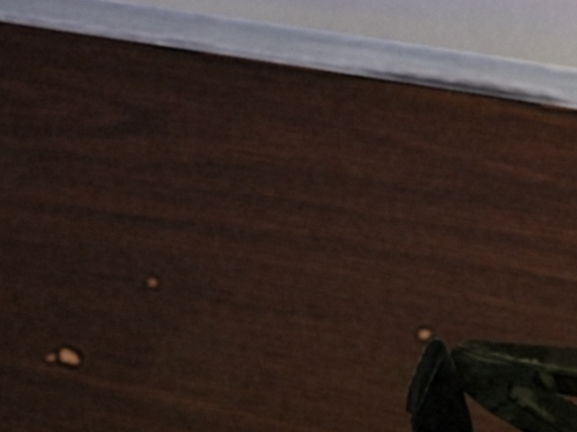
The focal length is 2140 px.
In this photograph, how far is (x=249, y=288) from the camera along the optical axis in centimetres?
85.4

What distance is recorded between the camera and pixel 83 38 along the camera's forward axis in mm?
954

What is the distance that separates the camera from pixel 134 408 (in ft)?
2.68

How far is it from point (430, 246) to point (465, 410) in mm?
325

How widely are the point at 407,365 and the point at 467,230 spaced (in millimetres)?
74

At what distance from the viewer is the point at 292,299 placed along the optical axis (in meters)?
0.85

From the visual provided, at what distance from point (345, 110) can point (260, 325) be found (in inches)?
4.82

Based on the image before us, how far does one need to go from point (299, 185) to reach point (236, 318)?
7.5cm

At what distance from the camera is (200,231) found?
87.5cm

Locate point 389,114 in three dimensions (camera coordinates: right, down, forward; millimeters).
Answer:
(43, -43, 915)

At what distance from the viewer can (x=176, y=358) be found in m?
0.83

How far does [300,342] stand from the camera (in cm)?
83.4

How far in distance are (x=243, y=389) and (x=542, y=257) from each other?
0.14m

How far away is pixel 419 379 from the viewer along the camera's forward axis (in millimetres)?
508

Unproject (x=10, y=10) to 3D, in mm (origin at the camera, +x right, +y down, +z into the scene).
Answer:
(-129, -95, 997)

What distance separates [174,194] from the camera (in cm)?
88.9

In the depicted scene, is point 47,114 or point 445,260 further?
point 47,114

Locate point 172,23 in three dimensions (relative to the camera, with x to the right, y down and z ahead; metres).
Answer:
(-0.053, -0.089, 0.986)

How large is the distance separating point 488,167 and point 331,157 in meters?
0.07

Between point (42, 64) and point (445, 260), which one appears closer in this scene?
point (445, 260)
